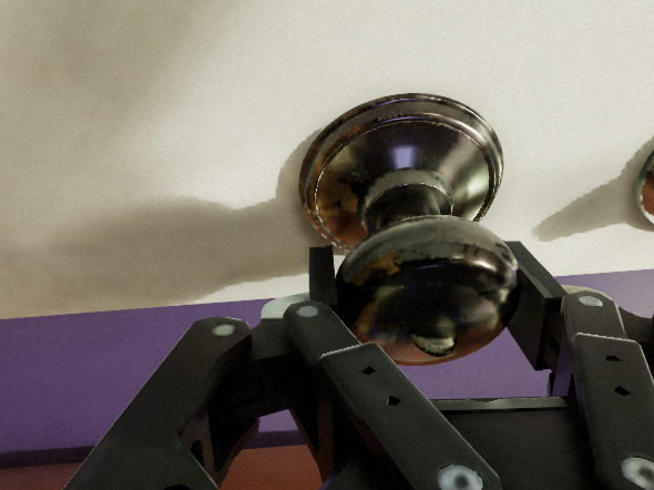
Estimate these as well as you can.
**Question:** What's the camera depth reading for the surface at <518, 317>?
**Answer:** 15.1 cm

**Question:** How far away from the viewer does the surface at <167, 349> sit?
**Answer:** 42.5 cm

**Question:** Give me the direct distance from the surface at <167, 349> to the surface at <44, 234>.
**Answer:** 24.9 cm

**Question:** Which is at less depth: the surface at <177, 161> or the surface at <28, 55>?
**Answer:** the surface at <28, 55>

